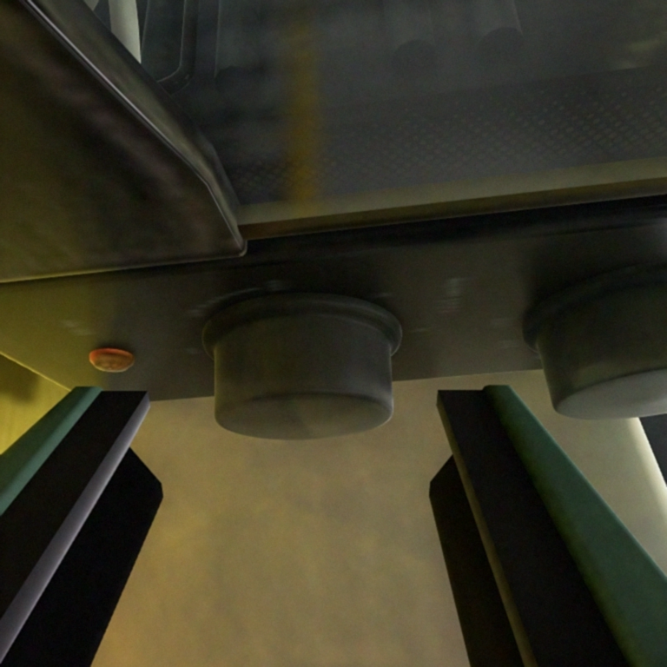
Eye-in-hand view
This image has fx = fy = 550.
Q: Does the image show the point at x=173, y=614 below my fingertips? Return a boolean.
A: True.
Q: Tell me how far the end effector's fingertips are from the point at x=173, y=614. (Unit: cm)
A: 6.4 cm.
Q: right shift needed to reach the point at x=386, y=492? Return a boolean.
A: True
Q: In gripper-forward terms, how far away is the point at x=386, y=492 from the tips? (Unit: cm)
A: 3.2 cm.
